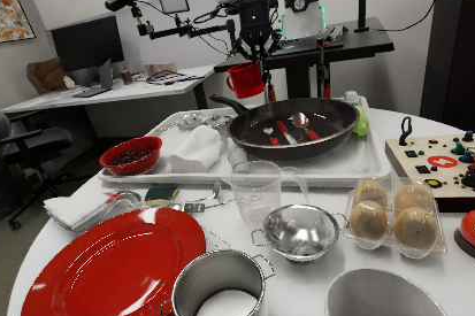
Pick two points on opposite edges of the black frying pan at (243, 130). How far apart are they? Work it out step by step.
Physical size ≈ 29.3 cm
Edge pixels: (226, 127), (351, 131)
Apparent size = √((351 - 226)² + (131 - 127)²) = 125 px
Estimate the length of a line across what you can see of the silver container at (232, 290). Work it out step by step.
Physical size ≈ 10.3 cm
Edge pixels: (169, 299), (267, 313)
Apparent size = √((267 - 169)² + (313 - 299)²) = 99 px
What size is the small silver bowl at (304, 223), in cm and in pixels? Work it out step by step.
Physical size ≈ 9.9 cm
Edge pixels: (268, 214), (333, 246)
Apparent size = √((333 - 268)² + (246 - 214)²) = 72 px
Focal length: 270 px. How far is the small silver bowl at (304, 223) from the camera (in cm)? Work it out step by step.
Distance from the camera = focal length × physical size / apparent size = 270 × 9.9 / 72 = 37.1 cm
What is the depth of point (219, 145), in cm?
67.8
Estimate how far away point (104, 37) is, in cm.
221.2
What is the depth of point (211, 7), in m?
2.014
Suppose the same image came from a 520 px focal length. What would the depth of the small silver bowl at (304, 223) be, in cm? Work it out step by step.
Distance from the camera = focal length × physical size / apparent size = 520 × 9.9 / 72 = 71.5 cm
